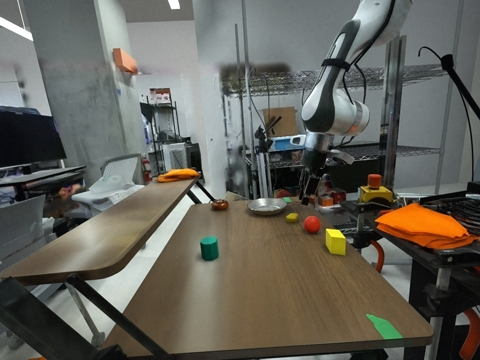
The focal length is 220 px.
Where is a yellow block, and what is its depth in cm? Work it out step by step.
Location: (334, 242)
Edges: (335, 229), (335, 254)
Size in the image = 254 − 229 = 25 px
Physical size ≈ 5.3 cm
Distance = focal length × physical size ÷ size in the image = 220 × 5.3 ÷ 25 = 46.6 cm
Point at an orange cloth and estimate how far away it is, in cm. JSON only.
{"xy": [445, 234], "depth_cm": 46.5}
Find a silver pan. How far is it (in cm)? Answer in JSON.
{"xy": [262, 209], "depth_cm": 77.8}
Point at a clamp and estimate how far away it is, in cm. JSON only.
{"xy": [358, 240], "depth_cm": 64.6}
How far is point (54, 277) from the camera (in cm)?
26.4
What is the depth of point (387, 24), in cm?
48.7
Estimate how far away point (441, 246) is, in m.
0.446
